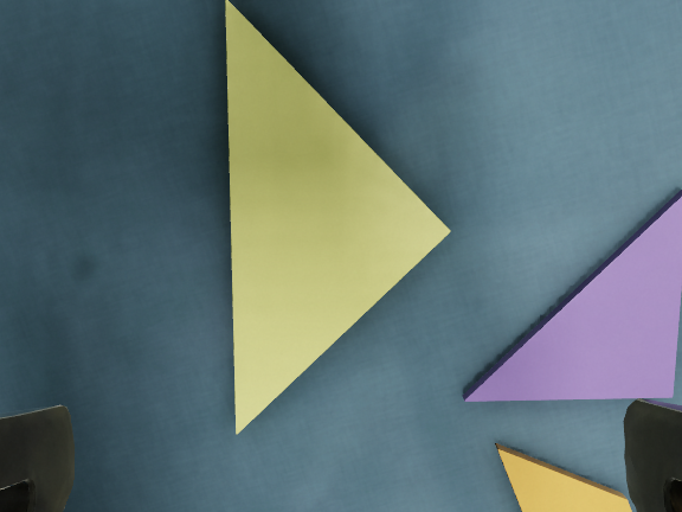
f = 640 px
Prompt: Camera distance of the surface at (574,48)? In meters, please.
Response: 0.171

Prompt: Tell me the distance from the viewpoint to the surface at (90,482). In meters, please.
Response: 0.194

Prompt: Could you estimate how far the surface at (330,479) is from the camera? In meters, please.
Response: 0.193

Prompt: From where this photo was taken, how far away is the surface at (348,123)? In meters, please.
Response: 0.174

